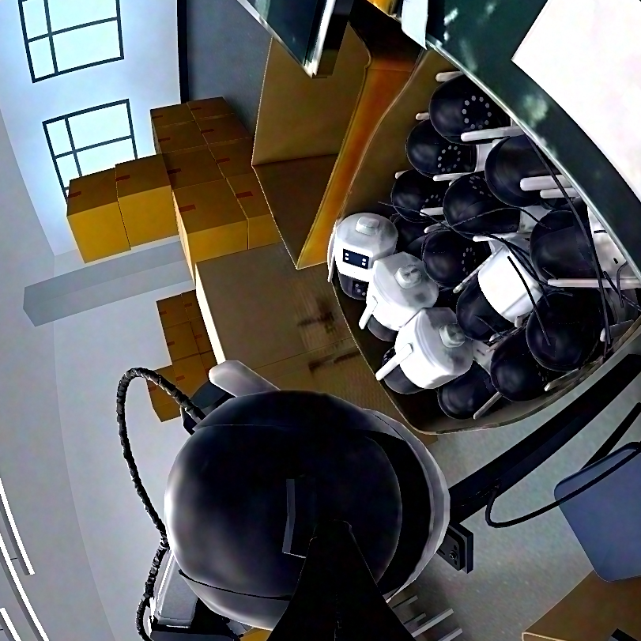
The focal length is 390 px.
Along the camera's viewing axis, the surface at (363, 502) is 119 millimetres out.
Between the surface at (544, 255) and the surface at (563, 401), the more distant from the lens is the surface at (563, 401).
The distance from the camera to the surface at (283, 346) is 1818 millimetres.
In this image, the depth of the surface at (519, 318) is roughly 524 millimetres.
The distance from the camera to the surface at (519, 178) is 438 millimetres.
The real-world distance between the surface at (544, 255) and the surface at (563, 401) is approximately 948 millimetres.
The distance of the surface at (375, 395) from the surface at (519, 318) is about 1406 millimetres.
The surface at (375, 395) is at a depth of 1880 millimetres.
